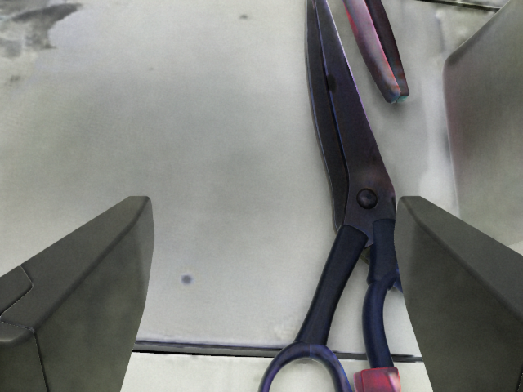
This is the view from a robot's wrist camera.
left or right from the fingertips to the thread snips	Right.
left or right from the fingertips to the point at [496, 133]	Right.
left or right from the fingertips to the point at [487, 196]	Right.
